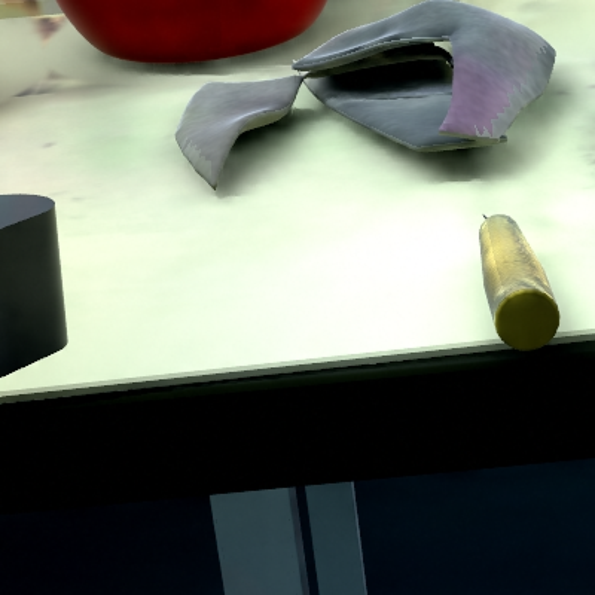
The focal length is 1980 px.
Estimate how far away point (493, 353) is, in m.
0.548
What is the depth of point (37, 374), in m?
0.552
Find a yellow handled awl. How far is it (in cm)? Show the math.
Pixel: (525, 286)
Endpoints: (485, 288), (544, 271)
Span in pixels = √((544 − 485)² + (288 − 271)²) = 61 px
Physical span ≈ 1.7 cm
Distance = focal length × physical span ÷ span in pixels = 1980 × 1.7 ÷ 61 = 55.2 cm
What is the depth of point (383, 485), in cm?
231.6
